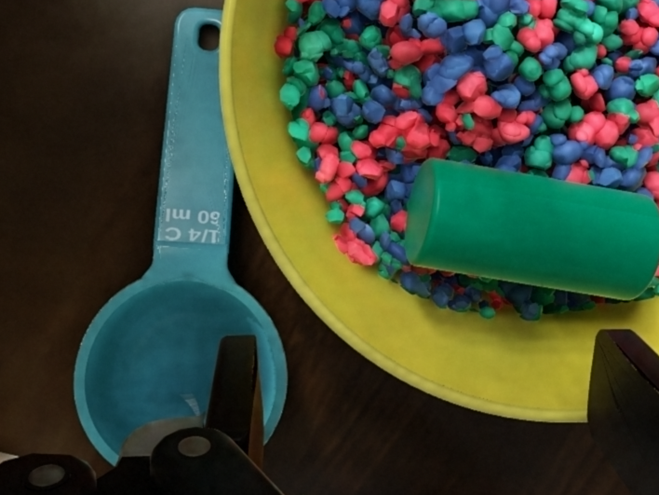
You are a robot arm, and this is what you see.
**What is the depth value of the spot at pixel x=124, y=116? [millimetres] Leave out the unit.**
266

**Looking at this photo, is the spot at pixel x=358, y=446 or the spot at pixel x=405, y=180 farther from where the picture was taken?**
spot at pixel x=358, y=446

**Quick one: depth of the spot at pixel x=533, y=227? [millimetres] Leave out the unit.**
209

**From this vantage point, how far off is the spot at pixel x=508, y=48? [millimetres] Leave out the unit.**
213

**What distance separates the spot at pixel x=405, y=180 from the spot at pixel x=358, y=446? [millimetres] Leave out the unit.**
106

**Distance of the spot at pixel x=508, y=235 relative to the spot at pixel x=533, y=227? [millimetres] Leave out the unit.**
7

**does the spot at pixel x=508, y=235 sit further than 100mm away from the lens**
yes

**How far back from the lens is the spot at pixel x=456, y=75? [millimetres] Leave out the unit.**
215

